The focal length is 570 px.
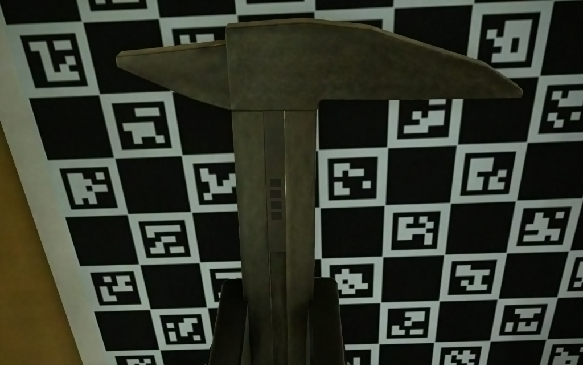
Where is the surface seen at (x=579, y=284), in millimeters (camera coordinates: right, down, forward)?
(96, 34, 191)

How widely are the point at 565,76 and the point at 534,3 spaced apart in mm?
23

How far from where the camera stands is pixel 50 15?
0.480 feet

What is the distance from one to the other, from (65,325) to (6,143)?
76 mm

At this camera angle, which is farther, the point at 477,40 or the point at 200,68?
the point at 477,40

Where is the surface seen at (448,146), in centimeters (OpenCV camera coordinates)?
(4.5, -1.0, 16.5)

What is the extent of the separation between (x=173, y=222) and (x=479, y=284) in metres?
0.103

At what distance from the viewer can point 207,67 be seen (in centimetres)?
10.3

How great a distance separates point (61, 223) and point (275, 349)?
85mm

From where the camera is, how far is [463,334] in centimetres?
20.3

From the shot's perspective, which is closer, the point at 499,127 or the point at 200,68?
the point at 200,68

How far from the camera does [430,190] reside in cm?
17.2

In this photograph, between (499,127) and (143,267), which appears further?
(143,267)

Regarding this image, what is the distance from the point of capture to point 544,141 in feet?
0.536

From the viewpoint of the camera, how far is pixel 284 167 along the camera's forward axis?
4.42 inches

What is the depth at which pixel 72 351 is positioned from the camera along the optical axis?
21.8 centimetres

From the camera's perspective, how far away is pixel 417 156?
0.546ft

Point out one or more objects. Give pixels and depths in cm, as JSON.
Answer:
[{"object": "grey metal caliper", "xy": [272, 214], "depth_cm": 11.7}]
